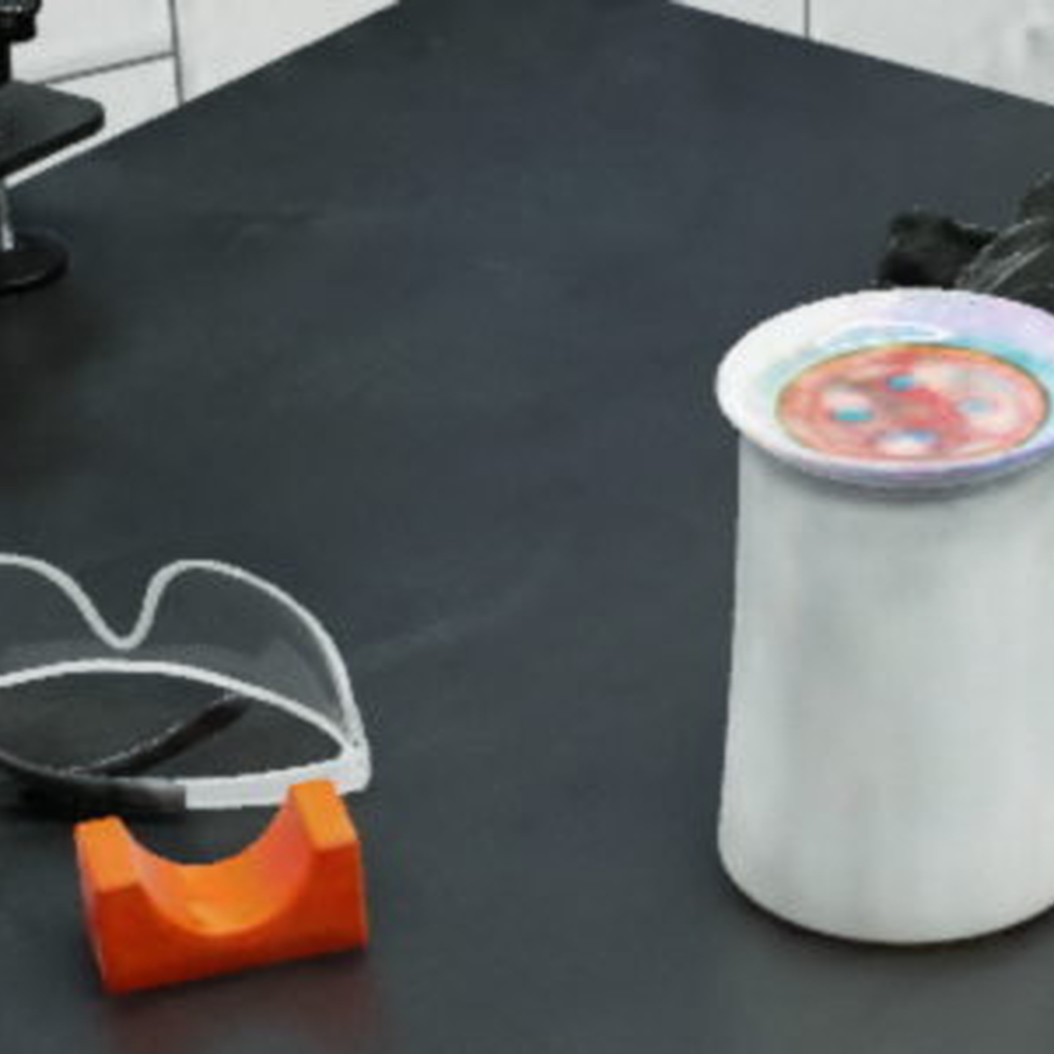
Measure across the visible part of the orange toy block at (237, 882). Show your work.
Physical span ≈ 6.4 cm
Opposite edges: (84, 911), (360, 859)
Span in pixels = √((360 - 84)² + (911 - 859)²) = 281 px
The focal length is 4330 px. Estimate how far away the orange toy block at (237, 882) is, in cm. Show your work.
Depth = focal length · physical span / span in pixels = 4330 · 6.4 / 281 = 98.6 cm
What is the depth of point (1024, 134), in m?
1.387
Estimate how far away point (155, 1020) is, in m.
0.980
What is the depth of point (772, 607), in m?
0.973
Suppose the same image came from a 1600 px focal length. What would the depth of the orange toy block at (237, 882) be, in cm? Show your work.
Depth = focal length · physical span / span in pixels = 1600 · 6.4 / 281 = 36.4 cm
